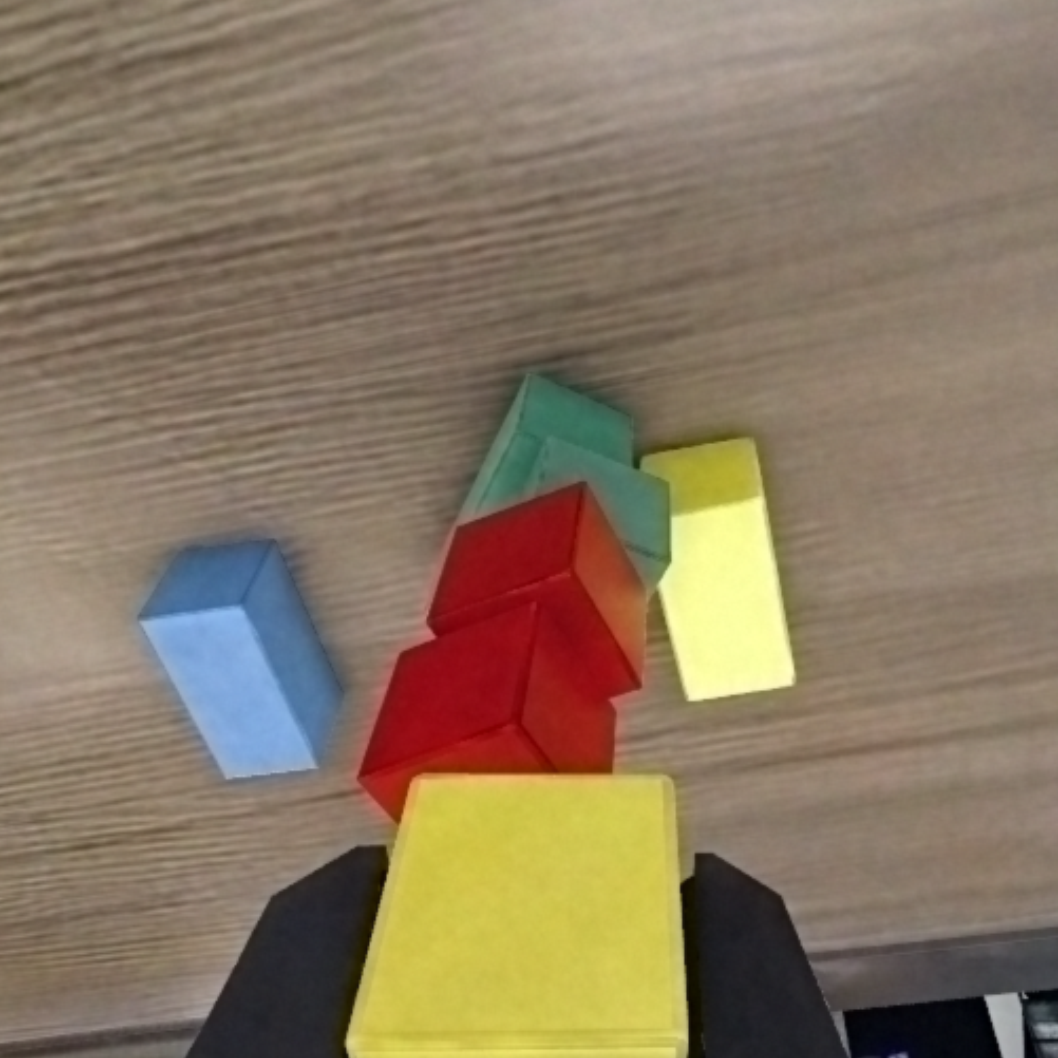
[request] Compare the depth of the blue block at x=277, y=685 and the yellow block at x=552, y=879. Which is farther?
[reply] blue block
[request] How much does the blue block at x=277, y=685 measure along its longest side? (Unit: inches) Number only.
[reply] 2.6
